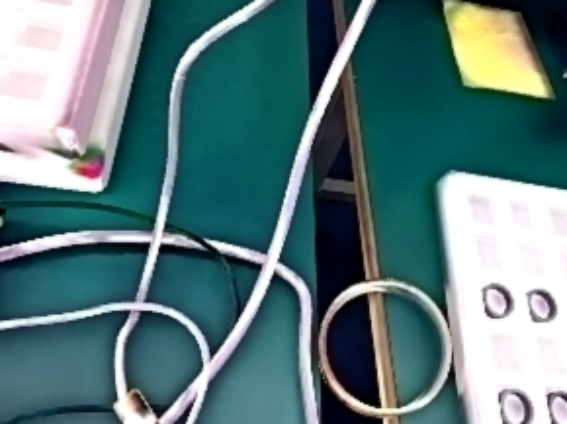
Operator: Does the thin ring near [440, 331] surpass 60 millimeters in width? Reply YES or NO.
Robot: YES
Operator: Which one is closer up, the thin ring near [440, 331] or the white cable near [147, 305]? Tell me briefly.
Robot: Should be the white cable.
